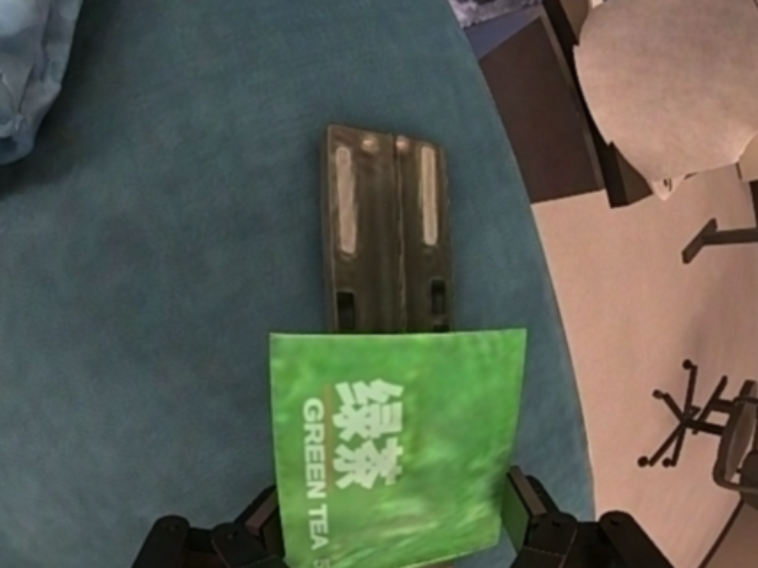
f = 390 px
Gripper-frame vertical error to the long dark slab located at (x=380, y=194)?
Answer: 121 millimeters up.
How far do I shift left or right to line up with the long dark slab located at (x=380, y=194)?
Answer: 9 millimeters left.
how far do I still have to push forward to be even with the long dark slab located at (x=380, y=194)
Answer: 23 millimeters.
